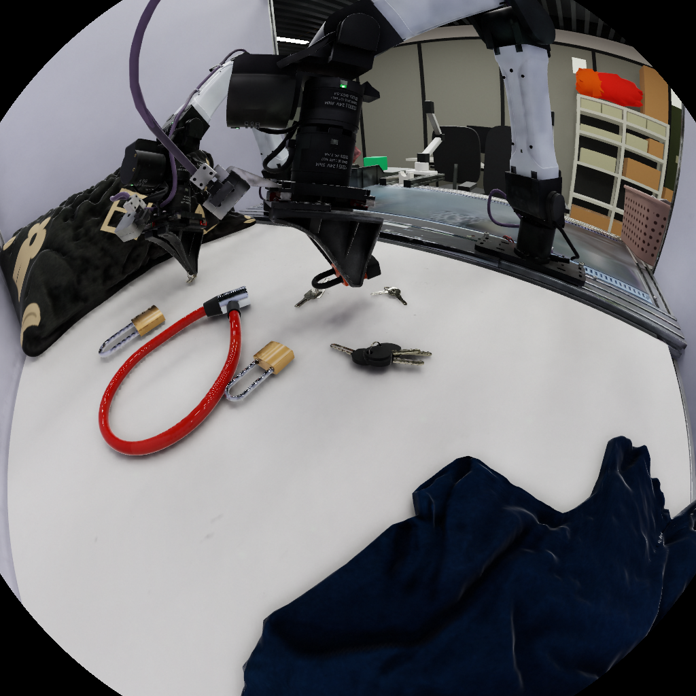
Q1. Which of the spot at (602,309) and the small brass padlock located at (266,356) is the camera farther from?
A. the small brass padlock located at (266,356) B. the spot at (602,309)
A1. B.

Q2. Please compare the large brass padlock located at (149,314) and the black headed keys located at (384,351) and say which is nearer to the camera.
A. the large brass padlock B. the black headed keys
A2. B.

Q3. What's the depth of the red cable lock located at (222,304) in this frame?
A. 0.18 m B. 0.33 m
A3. B.

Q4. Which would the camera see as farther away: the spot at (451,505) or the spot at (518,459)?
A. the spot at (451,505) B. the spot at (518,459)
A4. B.

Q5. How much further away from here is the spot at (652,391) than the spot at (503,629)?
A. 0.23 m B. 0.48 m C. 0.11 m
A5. C.

